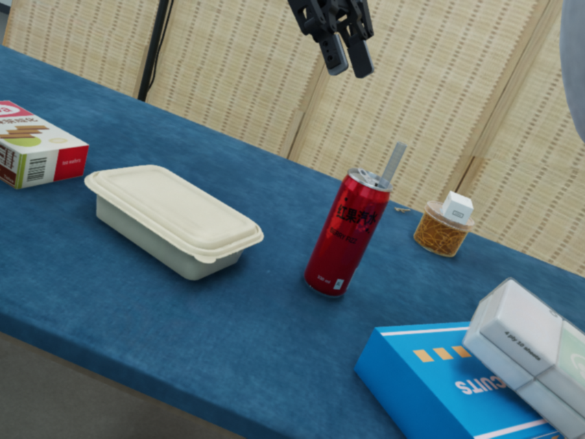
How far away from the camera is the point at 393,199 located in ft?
5.046

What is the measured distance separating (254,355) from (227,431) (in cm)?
6.8

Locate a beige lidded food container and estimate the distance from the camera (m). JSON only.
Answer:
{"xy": [176, 263], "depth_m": 0.534}

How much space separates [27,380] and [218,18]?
113.6cm

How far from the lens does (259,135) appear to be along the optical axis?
1655mm

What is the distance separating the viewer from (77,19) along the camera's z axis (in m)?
1.604

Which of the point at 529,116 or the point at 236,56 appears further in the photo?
the point at 236,56

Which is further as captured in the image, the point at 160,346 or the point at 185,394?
the point at 160,346

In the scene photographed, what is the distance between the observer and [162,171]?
639 mm

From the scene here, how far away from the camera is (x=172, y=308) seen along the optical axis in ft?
1.595

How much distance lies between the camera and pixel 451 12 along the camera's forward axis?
1.363m

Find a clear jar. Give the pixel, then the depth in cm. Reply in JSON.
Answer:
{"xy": [444, 243], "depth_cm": 85.7}

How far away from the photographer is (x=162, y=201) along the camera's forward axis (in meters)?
0.568

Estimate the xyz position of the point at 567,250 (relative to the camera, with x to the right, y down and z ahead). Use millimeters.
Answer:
(687, 78, 1301)

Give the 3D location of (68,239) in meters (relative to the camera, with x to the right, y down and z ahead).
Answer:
(-0.233, 0.020, 0.528)

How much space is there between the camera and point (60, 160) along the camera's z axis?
619mm

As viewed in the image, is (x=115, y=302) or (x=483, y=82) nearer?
(x=115, y=302)

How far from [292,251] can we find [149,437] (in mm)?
810

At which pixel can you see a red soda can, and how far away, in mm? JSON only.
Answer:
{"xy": [325, 276], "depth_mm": 593}

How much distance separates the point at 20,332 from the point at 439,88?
1.263 meters

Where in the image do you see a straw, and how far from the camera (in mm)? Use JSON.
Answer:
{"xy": [383, 179], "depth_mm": 559}
